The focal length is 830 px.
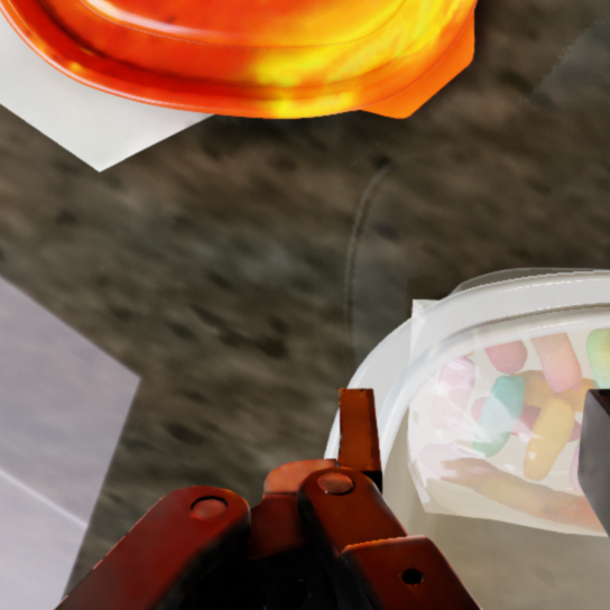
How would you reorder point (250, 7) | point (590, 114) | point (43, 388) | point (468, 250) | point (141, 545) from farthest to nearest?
point (43, 388)
point (468, 250)
point (590, 114)
point (250, 7)
point (141, 545)

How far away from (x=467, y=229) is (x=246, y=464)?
0.131 metres

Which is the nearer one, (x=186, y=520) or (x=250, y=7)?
(x=186, y=520)

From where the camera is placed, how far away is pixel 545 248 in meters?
0.296

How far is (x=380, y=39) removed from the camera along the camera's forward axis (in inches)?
10.35

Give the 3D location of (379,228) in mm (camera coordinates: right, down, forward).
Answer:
(26, -27, 293)

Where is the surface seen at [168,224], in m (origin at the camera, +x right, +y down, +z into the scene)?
(-0.047, -0.028, 0.293)

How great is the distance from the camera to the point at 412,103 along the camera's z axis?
0.268m

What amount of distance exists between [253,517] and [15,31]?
0.199m

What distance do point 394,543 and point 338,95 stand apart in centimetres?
18.6

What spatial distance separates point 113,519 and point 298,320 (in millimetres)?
122

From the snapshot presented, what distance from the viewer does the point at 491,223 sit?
0.292m

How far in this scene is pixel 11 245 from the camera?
29.6cm

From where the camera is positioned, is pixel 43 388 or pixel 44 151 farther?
pixel 43 388

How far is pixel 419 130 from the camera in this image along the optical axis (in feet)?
0.912

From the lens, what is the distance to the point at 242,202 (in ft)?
0.949

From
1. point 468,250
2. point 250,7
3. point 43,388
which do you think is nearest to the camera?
point 250,7

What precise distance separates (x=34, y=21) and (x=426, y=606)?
22.2 cm

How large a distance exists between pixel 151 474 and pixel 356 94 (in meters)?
0.175

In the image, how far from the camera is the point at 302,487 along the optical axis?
122 millimetres

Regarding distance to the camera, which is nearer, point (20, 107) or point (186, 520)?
point (186, 520)

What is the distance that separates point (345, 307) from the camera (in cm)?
30.6

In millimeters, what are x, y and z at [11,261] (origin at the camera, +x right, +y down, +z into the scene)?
(-104, -15, 299)
